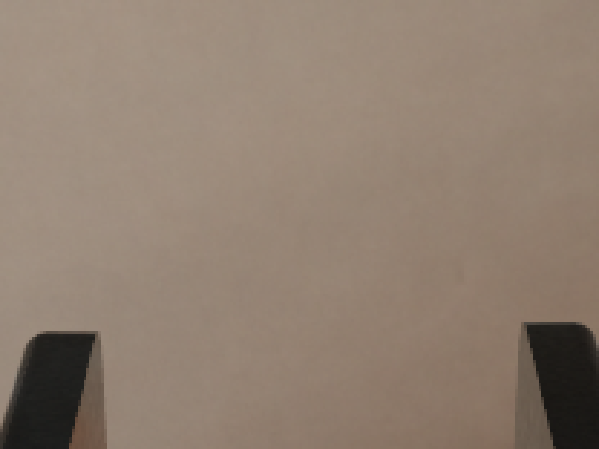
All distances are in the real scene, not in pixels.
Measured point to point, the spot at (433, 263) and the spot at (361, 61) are 5 cm apart.
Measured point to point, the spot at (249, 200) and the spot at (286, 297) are 3 cm apart.
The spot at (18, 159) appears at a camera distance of 45 cm.
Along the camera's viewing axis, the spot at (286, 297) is 47 cm out.
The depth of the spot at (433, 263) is 46 cm.
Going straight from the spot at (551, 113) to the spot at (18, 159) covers 13 cm.
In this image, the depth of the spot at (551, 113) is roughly 45 cm.
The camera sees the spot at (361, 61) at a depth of 44 cm.
